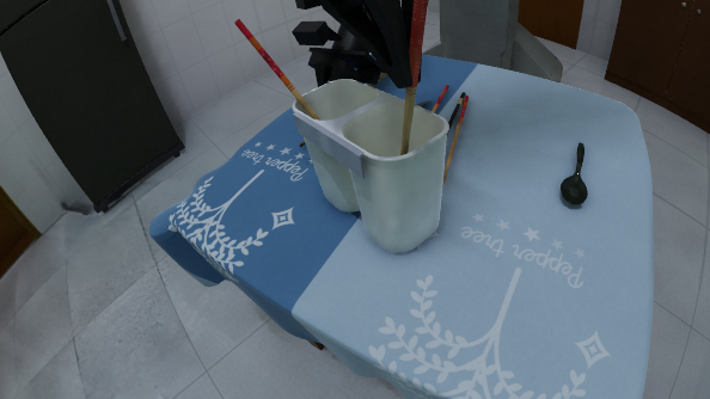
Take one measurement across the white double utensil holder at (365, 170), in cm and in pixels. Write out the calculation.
Physical size ≈ 14.0 cm
Opposite edges: (300, 134), (442, 194)
Size in the image = sqrt((442 - 300)^2 + (194 - 134)^2) = 154 px
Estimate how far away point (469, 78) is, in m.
0.559
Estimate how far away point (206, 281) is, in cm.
48.9
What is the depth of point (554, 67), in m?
0.902
